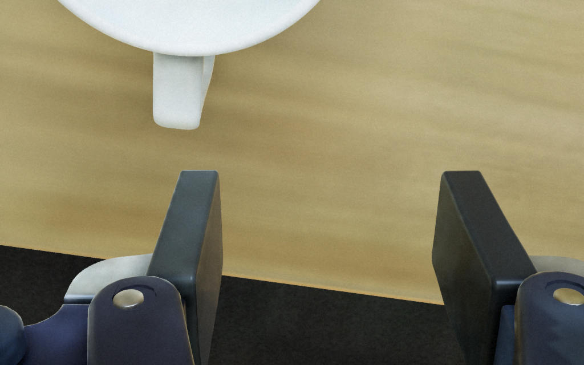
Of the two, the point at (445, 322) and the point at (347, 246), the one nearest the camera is the point at (347, 246).
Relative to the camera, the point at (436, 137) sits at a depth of 0.308m.
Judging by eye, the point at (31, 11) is 0.273m from the camera.
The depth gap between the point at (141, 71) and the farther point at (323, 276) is 0.065m.
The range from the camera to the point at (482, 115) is 0.302m.
